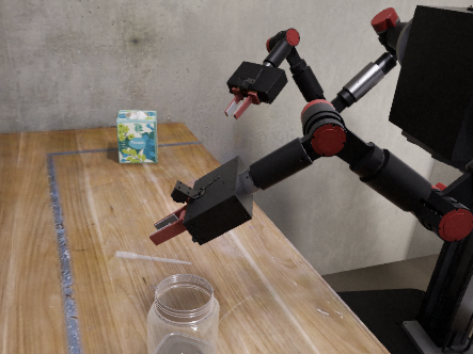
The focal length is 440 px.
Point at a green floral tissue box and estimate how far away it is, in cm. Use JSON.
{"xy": [138, 149], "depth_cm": 126.9}
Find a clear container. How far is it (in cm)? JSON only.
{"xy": [188, 327], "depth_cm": 57.6}
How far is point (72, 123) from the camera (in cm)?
152.8
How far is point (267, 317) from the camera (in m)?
0.748
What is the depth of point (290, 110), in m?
1.793
